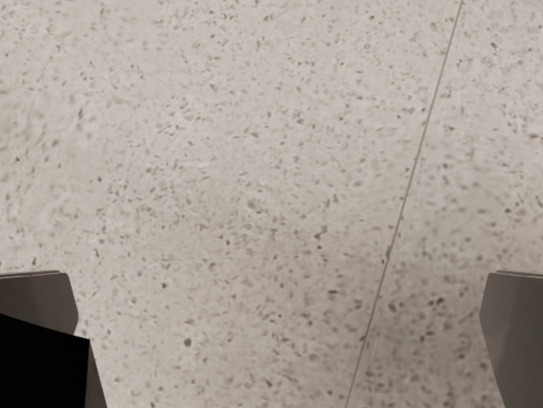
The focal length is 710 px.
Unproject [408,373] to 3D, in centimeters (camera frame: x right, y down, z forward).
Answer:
(4.7, 5.8, 24.4)

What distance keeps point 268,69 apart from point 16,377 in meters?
0.261

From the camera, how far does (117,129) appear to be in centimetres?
26.9

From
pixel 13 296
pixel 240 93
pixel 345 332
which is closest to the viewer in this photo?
pixel 13 296

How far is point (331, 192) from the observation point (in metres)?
0.260

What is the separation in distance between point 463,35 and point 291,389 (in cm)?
14.8

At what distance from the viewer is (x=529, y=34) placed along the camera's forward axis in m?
0.273

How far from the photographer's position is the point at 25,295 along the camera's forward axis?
10.8 centimetres

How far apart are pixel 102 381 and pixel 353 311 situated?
0.089m

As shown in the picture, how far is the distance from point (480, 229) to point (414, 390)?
0.062 meters

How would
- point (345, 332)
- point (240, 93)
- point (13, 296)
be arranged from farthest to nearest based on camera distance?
point (240, 93) > point (345, 332) > point (13, 296)

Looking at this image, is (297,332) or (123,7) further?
(123,7)

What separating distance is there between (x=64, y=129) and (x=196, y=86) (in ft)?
0.169

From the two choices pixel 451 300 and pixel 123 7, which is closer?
pixel 451 300

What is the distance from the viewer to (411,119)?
266 millimetres

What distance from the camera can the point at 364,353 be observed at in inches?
9.70

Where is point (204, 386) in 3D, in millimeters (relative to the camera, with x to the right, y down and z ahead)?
(-23, 62, 246)

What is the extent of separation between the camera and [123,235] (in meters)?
0.259

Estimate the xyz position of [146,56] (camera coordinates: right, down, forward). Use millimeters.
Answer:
(-48, -57, 275)

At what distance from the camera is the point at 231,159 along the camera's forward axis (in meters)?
0.264

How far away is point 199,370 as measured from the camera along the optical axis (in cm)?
24.7

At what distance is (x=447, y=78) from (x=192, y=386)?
0.147 m

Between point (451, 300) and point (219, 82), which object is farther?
point (219, 82)
